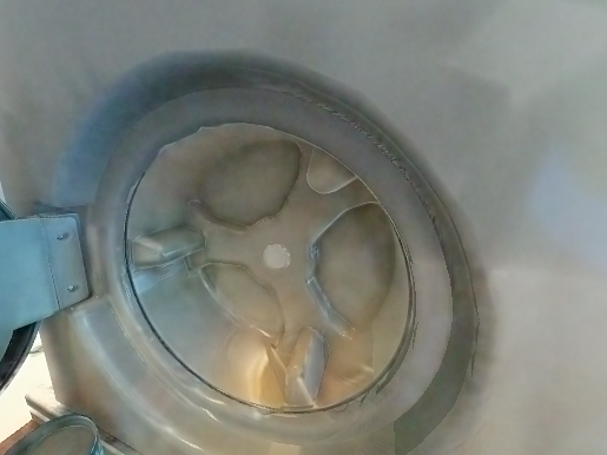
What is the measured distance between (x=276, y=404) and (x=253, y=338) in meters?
0.086

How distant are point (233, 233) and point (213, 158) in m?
0.078

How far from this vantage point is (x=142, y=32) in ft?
0.351

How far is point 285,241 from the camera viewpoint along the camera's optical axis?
0.785 feet

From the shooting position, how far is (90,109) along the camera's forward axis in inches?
4.93

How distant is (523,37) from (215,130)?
151mm

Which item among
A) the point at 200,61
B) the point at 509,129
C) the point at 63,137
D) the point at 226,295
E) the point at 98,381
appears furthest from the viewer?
the point at 226,295

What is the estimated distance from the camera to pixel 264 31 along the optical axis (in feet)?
0.315

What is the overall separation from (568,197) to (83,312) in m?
0.297

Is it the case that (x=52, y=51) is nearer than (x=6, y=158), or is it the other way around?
(x=52, y=51)

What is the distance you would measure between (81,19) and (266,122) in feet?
0.334

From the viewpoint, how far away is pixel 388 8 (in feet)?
0.283

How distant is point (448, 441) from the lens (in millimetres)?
121

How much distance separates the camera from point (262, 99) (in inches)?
5.06

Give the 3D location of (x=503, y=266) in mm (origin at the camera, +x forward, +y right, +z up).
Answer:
(97, 71, -15)

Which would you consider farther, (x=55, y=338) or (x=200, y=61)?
(x=55, y=338)

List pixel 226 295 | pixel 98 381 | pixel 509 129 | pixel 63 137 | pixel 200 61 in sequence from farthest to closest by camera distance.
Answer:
pixel 226 295 > pixel 98 381 > pixel 63 137 > pixel 200 61 > pixel 509 129

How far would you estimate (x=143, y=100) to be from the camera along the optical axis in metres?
0.133

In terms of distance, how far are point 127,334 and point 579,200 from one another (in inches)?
11.70

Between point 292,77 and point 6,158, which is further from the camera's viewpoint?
point 6,158

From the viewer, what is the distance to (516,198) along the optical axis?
9.1 cm

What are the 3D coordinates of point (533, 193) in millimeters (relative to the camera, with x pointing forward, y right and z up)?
(90, 74, 11)

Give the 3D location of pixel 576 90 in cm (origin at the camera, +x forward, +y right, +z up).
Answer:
(8.2, 7.8, 3.9)
